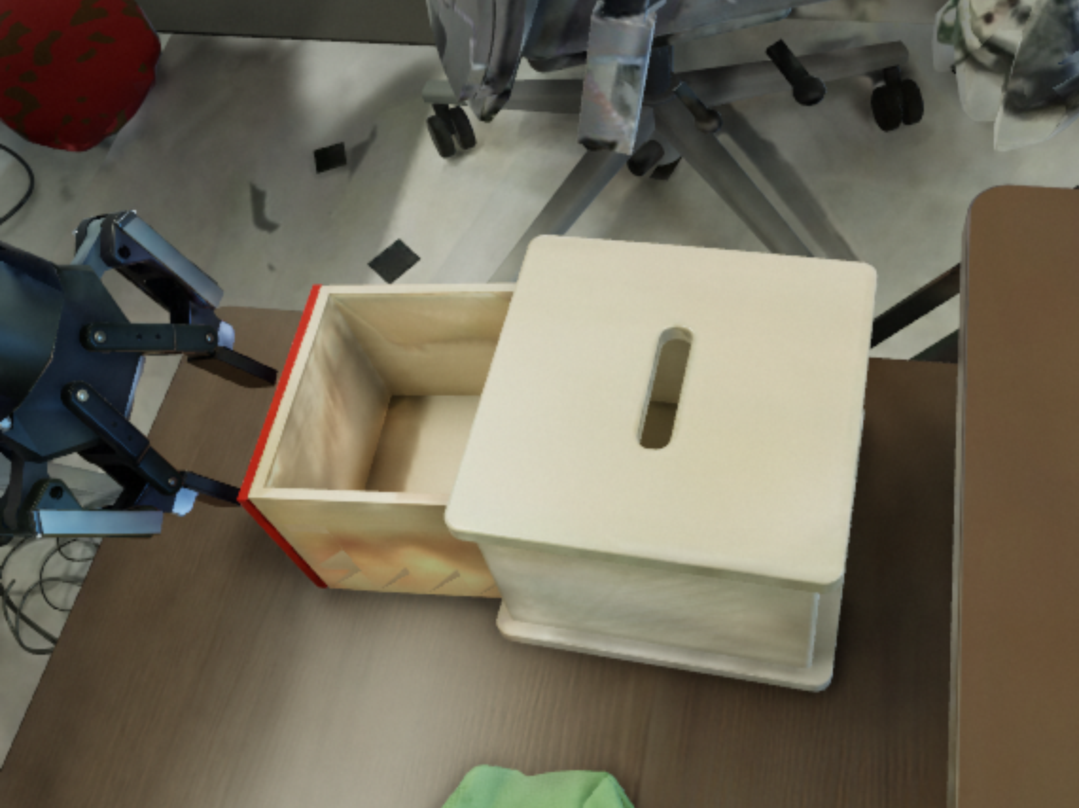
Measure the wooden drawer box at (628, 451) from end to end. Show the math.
Real span ≈ 25.0 cm
Endpoints: (270, 407), (855, 479)
Span in pixels = √((855 - 270)² + (479 - 407)²) = 589 px
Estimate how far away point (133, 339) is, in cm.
48.8
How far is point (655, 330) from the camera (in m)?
0.48
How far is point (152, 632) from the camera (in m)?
0.56
